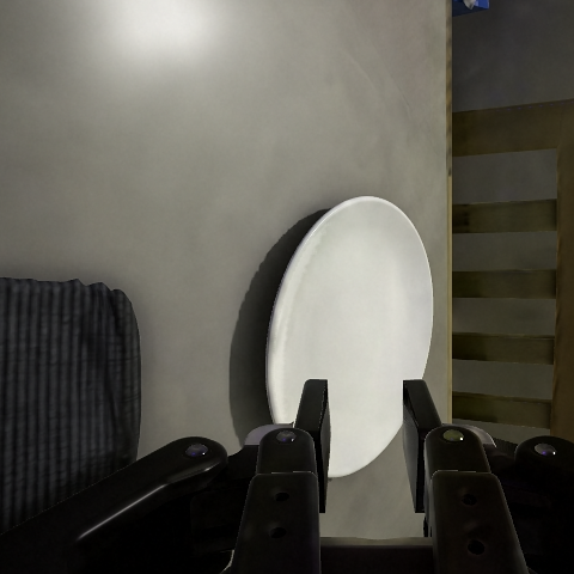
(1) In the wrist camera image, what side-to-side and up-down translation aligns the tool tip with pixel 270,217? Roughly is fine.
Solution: Left by 2 inches, up by 2 inches
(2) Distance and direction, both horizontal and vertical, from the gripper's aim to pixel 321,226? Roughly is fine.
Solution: Left by 1 inch, up by 2 inches
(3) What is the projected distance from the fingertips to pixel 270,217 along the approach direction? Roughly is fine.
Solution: 3 inches
